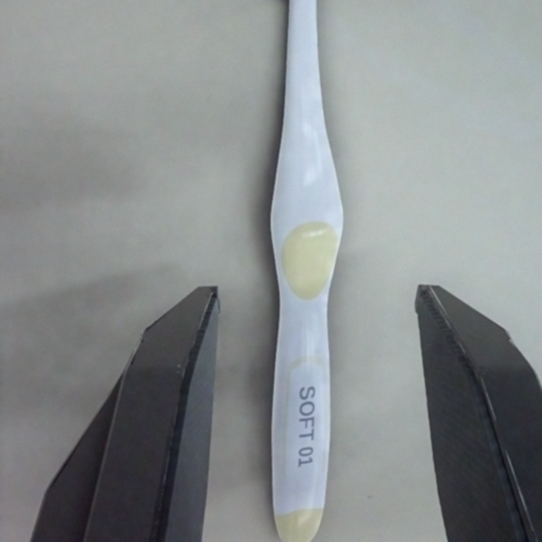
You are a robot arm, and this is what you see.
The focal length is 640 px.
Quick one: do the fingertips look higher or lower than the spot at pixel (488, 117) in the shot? lower
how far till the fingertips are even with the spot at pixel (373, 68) 3.2 centimeters
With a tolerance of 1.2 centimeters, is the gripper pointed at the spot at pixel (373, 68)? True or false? false
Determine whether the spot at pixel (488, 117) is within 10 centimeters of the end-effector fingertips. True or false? true
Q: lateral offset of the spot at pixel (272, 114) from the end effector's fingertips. left by 0.8 centimeters
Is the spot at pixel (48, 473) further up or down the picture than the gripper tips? down
